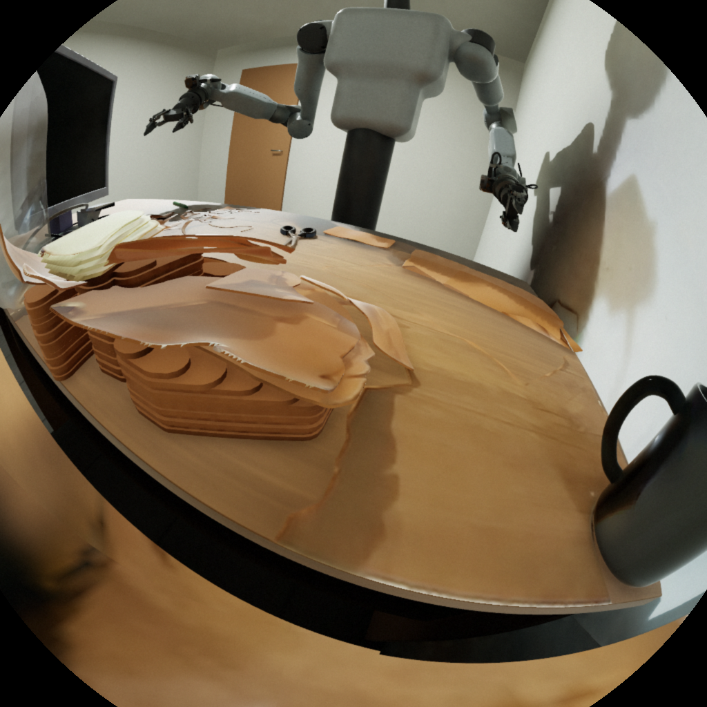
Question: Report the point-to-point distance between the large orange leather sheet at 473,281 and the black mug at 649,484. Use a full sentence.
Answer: The straight-line distance between the large orange leather sheet at 473,281 and the black mug at 649,484 is 387 mm.

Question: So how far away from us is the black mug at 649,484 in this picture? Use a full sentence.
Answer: The black mug at 649,484 appears at a camera distance of 85 mm.

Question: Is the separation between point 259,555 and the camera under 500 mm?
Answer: Yes

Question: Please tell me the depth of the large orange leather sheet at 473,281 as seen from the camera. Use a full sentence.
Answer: The z-distance from the camera to the large orange leather sheet at 473,281 is 424 mm.

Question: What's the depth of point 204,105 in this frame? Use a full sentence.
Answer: The distance between the lens and point 204,105 is 584 mm.

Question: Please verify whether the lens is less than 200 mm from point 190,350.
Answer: Yes

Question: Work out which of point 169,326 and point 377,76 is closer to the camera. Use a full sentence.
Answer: Looking at point 169,326 and point 377,76, what sits nearer the lens is point 169,326.

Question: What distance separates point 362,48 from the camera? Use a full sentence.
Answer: In camera coordinates, point 362,48 has a depth of 423 mm.

